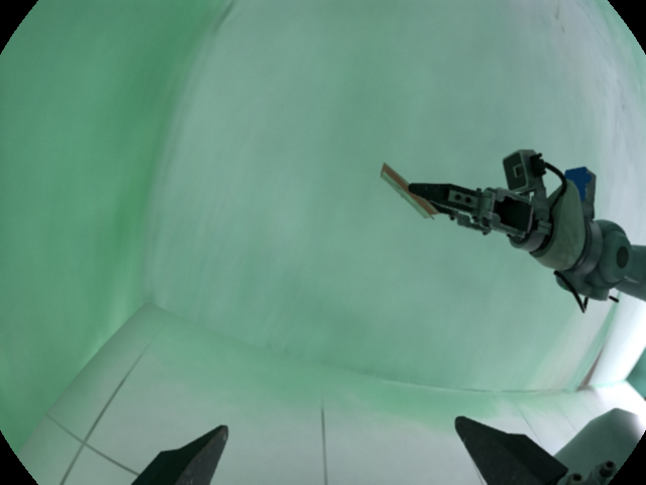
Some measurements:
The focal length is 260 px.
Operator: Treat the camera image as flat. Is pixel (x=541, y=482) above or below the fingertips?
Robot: Below
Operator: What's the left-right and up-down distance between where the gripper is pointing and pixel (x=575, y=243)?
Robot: 10.1 inches right, then 3.4 inches up
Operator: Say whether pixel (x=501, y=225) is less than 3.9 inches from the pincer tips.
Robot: No
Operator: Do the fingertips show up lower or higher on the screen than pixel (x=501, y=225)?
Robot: Lower
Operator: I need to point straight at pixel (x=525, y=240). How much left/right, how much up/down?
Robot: 7.8 inches right, then 3.6 inches up
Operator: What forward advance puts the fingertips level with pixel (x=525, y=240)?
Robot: Approx. 4.1 inches
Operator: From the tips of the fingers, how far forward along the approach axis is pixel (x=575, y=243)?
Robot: Approx. 2.9 inches
